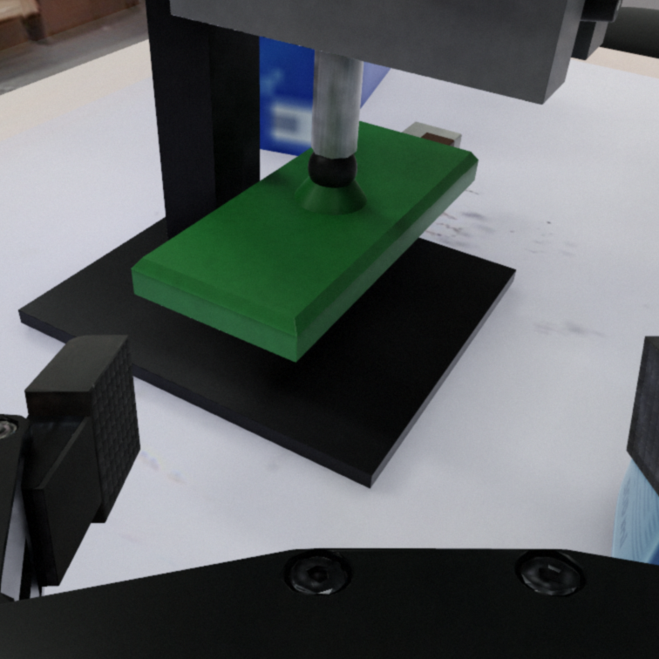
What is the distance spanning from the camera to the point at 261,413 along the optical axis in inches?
10.66

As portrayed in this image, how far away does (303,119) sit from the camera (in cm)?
44.4

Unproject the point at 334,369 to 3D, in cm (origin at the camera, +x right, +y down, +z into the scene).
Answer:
(0.2, 1.5, 29.2)

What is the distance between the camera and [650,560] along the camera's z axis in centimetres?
19.4

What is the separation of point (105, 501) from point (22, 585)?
0.068 ft

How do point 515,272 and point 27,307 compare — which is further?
point 515,272

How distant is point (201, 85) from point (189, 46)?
1.4 centimetres

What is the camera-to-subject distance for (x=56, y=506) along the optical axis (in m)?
0.077

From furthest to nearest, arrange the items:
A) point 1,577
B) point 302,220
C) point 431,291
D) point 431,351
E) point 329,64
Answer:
point 431,291 → point 431,351 → point 302,220 → point 329,64 → point 1,577

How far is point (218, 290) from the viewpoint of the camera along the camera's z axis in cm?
23.9

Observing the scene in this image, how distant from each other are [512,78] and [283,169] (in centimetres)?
12.9

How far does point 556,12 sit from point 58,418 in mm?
159

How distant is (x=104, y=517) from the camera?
0.305ft

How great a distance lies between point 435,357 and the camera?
0.986ft

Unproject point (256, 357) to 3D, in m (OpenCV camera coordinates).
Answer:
(-0.029, 0.011, 0.295)

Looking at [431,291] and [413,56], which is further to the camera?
[431,291]

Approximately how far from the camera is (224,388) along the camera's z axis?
28.0cm
